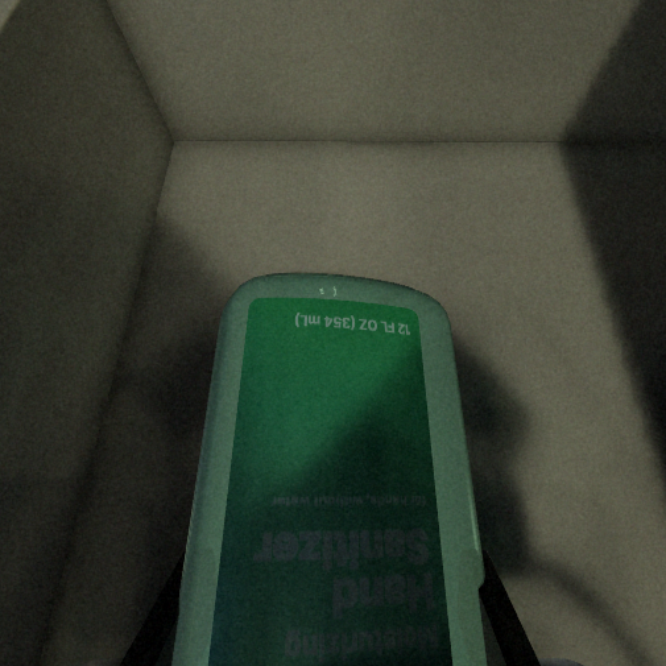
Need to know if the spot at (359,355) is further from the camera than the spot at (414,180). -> No.
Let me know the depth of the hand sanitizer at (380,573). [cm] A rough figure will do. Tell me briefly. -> 8 centimetres or so.
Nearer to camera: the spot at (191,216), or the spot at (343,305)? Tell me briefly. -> The spot at (343,305), it seems.
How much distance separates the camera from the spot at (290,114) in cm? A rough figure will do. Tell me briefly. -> About 21 centimetres from the camera.
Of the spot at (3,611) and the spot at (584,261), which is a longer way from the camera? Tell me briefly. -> My answer is the spot at (584,261).
